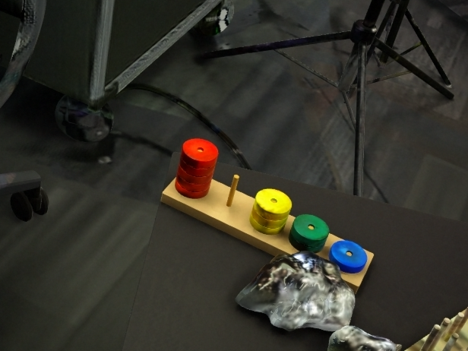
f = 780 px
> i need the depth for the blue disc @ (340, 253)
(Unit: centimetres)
74.9
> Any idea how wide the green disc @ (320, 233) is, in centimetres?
3.6
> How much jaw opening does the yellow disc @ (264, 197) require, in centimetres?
3.5
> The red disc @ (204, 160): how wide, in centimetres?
3.6
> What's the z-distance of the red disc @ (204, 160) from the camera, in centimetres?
76.0
